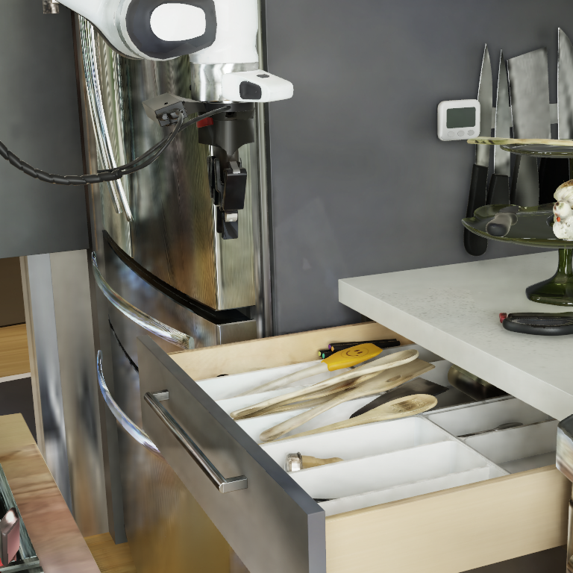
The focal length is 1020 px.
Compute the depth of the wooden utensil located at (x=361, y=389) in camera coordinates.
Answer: 150 centimetres.
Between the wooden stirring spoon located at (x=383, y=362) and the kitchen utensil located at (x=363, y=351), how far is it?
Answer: 10 centimetres.
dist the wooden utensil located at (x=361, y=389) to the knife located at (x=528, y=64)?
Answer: 67 centimetres.
